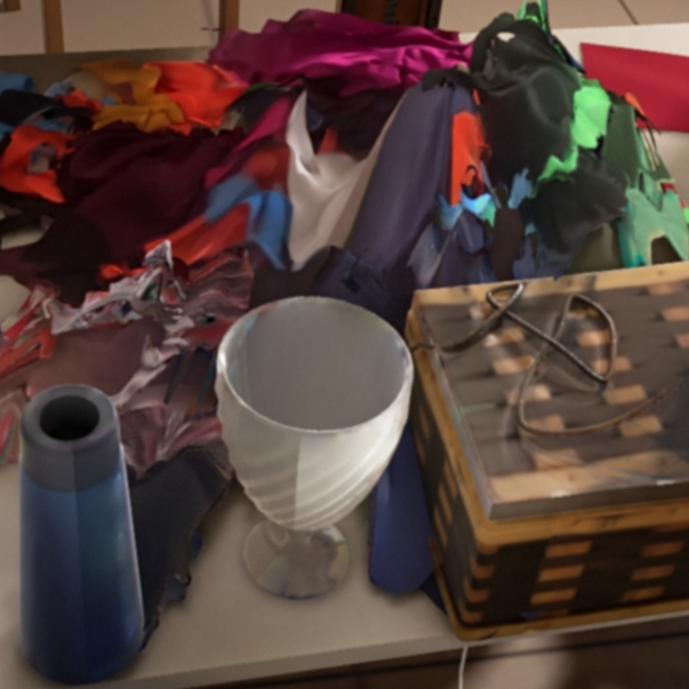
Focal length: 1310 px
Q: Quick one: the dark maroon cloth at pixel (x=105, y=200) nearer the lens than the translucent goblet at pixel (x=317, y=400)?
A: No.
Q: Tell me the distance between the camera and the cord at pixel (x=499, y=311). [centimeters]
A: 80.0 centimetres.
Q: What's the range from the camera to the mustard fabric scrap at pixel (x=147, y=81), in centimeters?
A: 114.8 centimetres.
